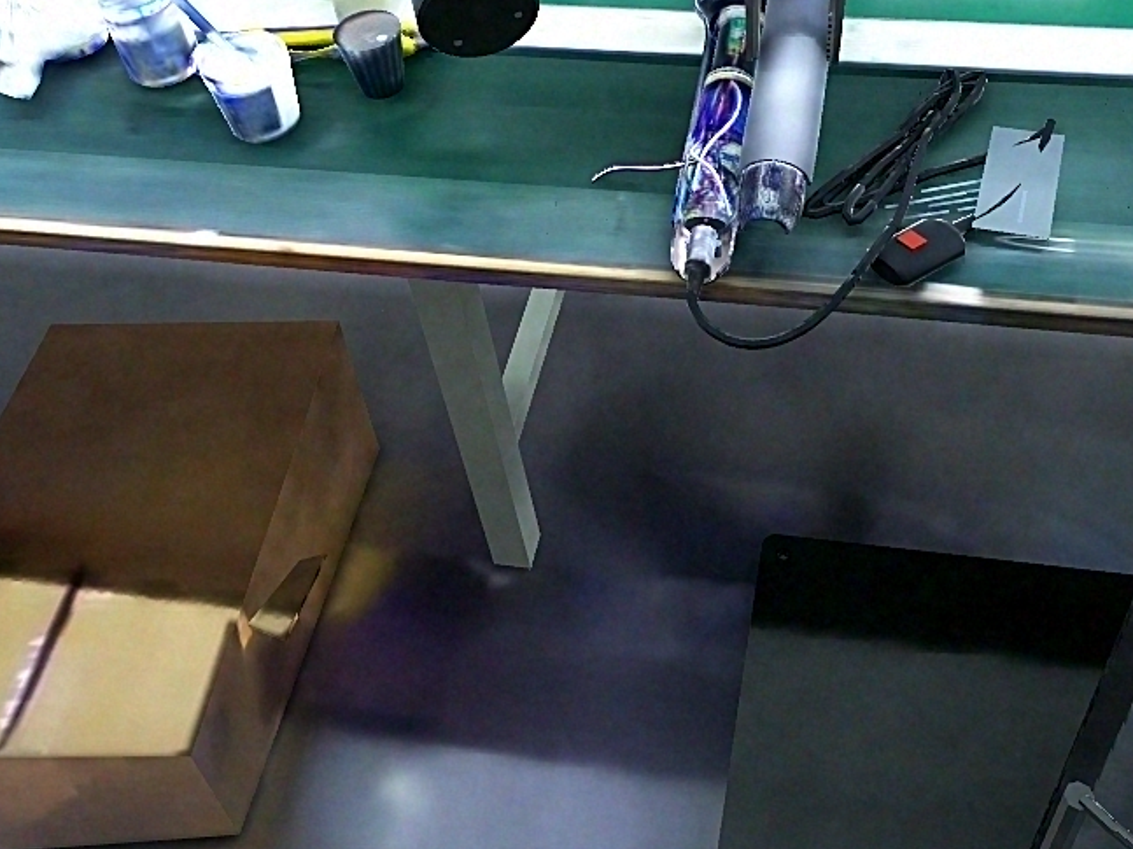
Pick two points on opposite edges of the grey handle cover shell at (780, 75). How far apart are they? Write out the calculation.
Actual size ≈ 4.2 cm
Edge pixels: (755, 73), (826, 80)
Size in pixels = sqrt((826 - 755)^2 + (80 - 73)^2) = 71 px
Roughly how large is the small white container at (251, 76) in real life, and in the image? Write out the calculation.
Actual size ≈ 7.5 cm
Edge pixels: (230, 33), (266, 141)
Size in pixels = sqrt((266 - 230)^2 + (141 - 33)^2) = 114 px
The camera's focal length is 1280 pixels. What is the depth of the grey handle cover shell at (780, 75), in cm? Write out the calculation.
Depth = focal length * actual size / size in pixels = 1280 * 4.2 / 71 = 75.7 cm
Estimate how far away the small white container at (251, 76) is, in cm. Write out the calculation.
Depth = focal length * actual size / size in pixels = 1280 * 7.5 / 114 = 84.2 cm
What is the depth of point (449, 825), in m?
1.277
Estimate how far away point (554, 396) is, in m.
1.636
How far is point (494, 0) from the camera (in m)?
0.636
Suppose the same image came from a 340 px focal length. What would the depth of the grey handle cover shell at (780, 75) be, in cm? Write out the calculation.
Depth = focal length * actual size / size in pixels = 340 * 4.2 / 71 = 20.1 cm
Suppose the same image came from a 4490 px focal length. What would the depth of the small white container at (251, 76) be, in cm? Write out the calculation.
Depth = focal length * actual size / size in pixels = 4490 * 7.5 / 114 = 295.4 cm
